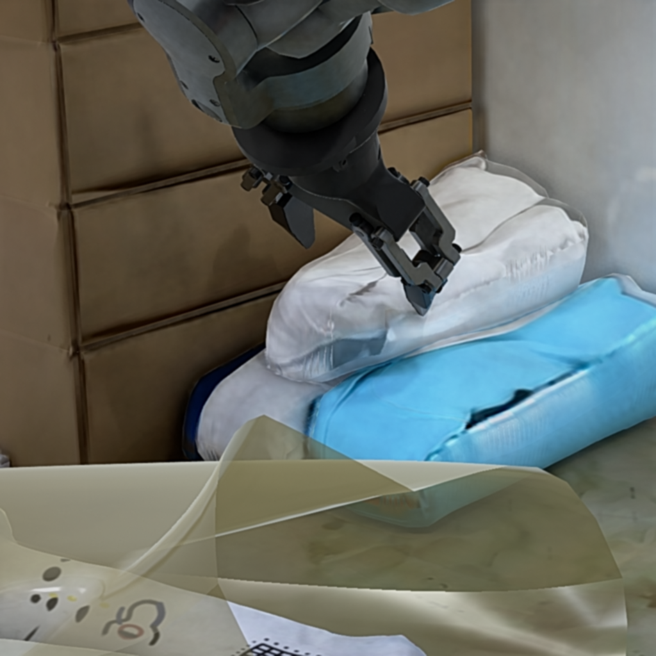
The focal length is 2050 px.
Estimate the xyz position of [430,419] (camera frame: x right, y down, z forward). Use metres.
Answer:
(0.053, 0.048, 1.073)

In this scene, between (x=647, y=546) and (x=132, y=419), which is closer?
(x=647, y=546)

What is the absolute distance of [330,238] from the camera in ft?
3.912

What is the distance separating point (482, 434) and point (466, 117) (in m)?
0.258

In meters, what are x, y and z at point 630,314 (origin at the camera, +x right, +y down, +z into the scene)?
(0.174, -0.008, 1.179)

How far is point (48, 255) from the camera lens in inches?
42.25

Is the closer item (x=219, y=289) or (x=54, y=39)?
(x=54, y=39)

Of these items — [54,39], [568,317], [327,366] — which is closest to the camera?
[54,39]

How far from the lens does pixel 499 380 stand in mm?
1111

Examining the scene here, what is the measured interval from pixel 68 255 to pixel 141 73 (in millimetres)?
103

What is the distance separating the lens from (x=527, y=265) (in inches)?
45.99

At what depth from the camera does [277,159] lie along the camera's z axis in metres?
0.947

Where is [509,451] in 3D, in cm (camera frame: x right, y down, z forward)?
(9.6, 6.6, 108.9)

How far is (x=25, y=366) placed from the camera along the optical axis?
3.651 feet

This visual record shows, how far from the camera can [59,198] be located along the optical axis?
3.457 feet

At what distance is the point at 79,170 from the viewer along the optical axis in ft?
3.454

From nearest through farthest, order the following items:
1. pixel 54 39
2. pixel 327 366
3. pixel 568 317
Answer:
1. pixel 54 39
2. pixel 327 366
3. pixel 568 317

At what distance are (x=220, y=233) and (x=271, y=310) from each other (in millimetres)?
51

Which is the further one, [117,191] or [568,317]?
[568,317]

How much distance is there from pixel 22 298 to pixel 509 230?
286 mm

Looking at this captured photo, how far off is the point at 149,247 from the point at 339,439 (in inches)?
5.69

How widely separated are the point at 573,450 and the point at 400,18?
0.270 meters

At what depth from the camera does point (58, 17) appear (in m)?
1.023
